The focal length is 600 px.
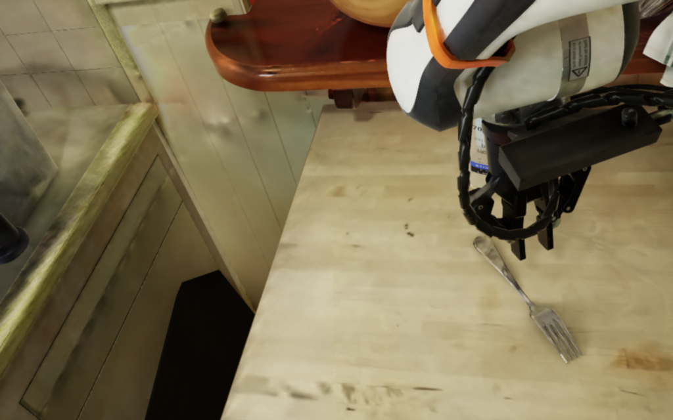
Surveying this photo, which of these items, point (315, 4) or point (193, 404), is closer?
point (315, 4)

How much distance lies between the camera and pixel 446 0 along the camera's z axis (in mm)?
336

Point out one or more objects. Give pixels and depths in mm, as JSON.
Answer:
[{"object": "fork", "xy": [481, 244], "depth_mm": 798}]

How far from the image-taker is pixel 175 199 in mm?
1353

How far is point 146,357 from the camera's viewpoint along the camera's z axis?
1245mm

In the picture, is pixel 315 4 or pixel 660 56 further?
pixel 315 4

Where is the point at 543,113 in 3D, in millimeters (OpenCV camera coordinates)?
(182, -84, 530)

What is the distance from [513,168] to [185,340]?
101.9 cm

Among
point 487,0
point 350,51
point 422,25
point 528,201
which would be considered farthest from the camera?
point 350,51

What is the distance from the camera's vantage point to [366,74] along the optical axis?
87.3 cm

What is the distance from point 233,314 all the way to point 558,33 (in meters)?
1.302

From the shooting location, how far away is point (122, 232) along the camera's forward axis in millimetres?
1168

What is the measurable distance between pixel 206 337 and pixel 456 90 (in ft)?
3.777

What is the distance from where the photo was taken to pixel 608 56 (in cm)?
42.1

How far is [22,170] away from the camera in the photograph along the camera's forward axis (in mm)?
1042

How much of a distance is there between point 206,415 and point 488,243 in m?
0.851

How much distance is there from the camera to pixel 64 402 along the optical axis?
3.328 ft

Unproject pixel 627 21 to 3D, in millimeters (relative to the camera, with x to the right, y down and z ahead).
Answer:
(198, -129, 412)
